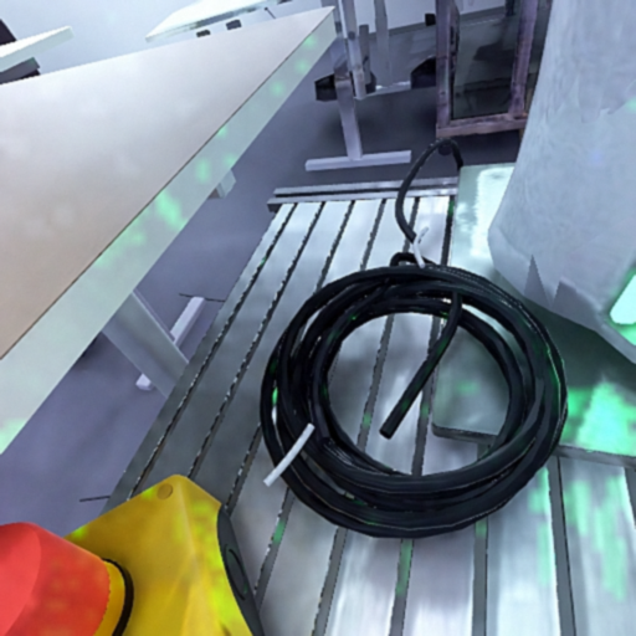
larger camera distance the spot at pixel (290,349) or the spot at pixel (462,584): The spot at pixel (290,349).
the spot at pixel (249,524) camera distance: 19.3cm.
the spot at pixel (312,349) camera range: 22.1cm.
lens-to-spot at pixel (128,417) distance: 124.1cm.
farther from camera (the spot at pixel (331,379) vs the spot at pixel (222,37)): The spot at pixel (222,37).
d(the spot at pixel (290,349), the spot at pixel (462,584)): 12.7cm.
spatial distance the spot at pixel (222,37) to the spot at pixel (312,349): 29.1cm.
